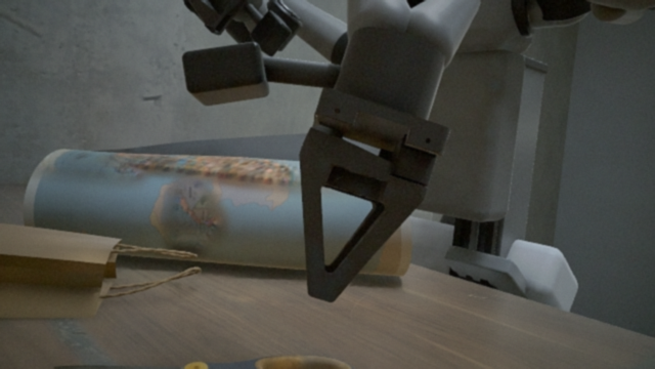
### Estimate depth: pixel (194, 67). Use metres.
Pixel (194, 67) lies at roughly 0.261 m from the camera.

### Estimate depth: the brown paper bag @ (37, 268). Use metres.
The brown paper bag @ (37, 268) lies at roughly 0.427 m from the camera.

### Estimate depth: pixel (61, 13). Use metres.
Pixel (61, 13) lies at roughly 1.211 m from the camera.

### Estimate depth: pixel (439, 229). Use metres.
Pixel (439, 229) lies at roughly 1.068 m from the camera.

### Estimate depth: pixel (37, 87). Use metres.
Pixel (37, 87) lies at roughly 1.194 m from the camera.

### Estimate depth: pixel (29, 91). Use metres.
Pixel (29, 91) lies at roughly 1.184 m from the camera.

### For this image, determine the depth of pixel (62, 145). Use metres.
The range from the camera to pixel (62, 145) is 1.244 m.

